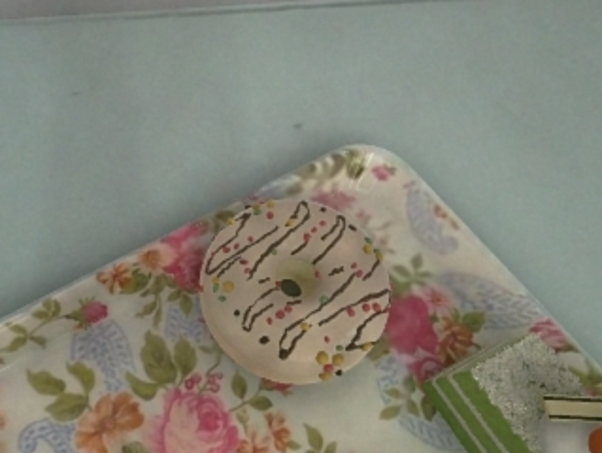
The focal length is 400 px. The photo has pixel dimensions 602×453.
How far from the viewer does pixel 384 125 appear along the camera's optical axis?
0.234m

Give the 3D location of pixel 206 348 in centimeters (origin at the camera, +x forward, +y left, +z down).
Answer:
(14.9, 4.0, 4.9)

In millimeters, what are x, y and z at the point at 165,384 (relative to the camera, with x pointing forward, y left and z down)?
(138, 54, 61)

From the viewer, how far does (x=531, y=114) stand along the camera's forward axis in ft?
0.854

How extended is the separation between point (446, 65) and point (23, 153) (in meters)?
0.233

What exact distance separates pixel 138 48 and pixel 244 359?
7.33 inches

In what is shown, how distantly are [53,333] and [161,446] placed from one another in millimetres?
60

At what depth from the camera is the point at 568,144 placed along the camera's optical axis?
25.5cm

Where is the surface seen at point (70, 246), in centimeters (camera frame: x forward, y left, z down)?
(15.7, 10.5, 0.9)

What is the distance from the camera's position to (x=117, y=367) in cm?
13.6

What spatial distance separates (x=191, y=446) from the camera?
13.1 centimetres

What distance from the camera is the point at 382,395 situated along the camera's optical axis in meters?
0.160

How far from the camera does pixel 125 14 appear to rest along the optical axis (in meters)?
0.234

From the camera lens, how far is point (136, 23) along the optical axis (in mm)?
232

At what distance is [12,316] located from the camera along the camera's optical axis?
4.74 inches
